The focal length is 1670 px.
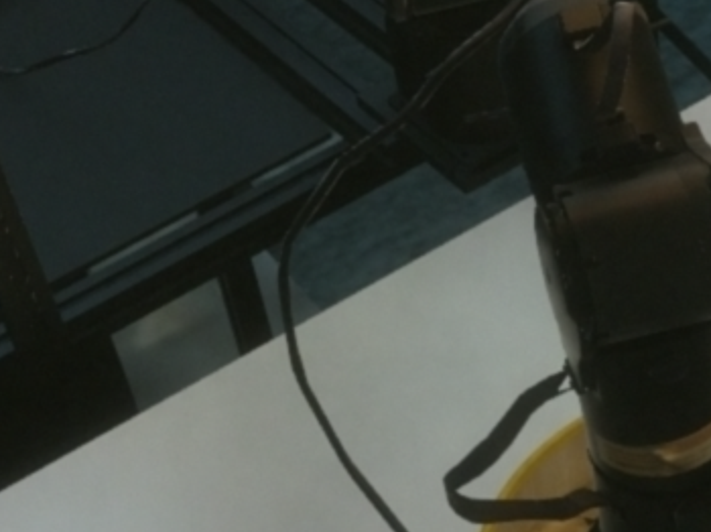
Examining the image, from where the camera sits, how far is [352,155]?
0.606 m

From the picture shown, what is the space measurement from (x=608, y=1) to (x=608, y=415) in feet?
0.479

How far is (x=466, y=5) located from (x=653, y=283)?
0.490 meters

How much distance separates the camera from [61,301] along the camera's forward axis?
109.7 centimetres

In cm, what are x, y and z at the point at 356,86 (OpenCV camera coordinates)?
(0.1, -12.5, 116.6)

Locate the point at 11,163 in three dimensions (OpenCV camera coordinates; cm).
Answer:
(-24.9, -7.4, 120.6)

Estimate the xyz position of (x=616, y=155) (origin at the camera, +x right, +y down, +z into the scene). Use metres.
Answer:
(0.086, -0.037, 0.556)

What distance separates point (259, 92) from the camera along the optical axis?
1.221 meters

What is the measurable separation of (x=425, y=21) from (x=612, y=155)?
0.464m

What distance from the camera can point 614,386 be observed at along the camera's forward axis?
0.578m

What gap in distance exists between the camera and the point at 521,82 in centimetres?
59.3

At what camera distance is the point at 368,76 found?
2463 millimetres

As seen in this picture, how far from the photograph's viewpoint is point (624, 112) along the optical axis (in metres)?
0.565

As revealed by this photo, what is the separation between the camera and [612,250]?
54.2cm

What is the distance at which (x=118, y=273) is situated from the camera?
111.1cm
